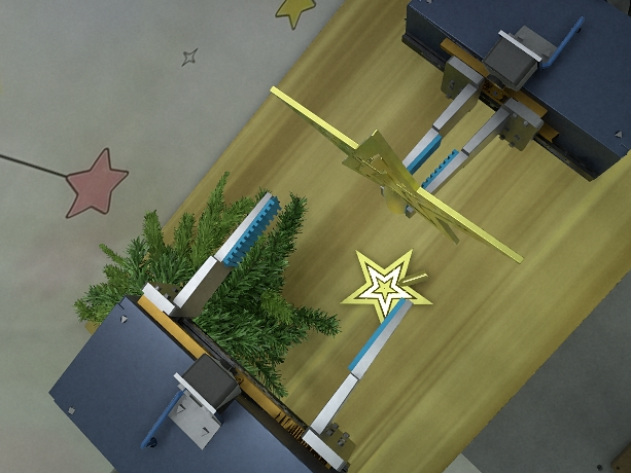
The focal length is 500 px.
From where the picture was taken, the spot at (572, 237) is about 728 millimeters away.
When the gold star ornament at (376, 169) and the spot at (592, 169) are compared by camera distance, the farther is the spot at (592, 169).
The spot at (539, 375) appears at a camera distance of 1022 millimeters.
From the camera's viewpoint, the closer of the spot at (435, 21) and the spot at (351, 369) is the spot at (351, 369).
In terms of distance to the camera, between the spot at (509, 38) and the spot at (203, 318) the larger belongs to the spot at (203, 318).
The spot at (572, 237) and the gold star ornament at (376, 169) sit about 594 millimeters from each other.
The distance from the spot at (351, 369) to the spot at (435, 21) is 219 millimeters.
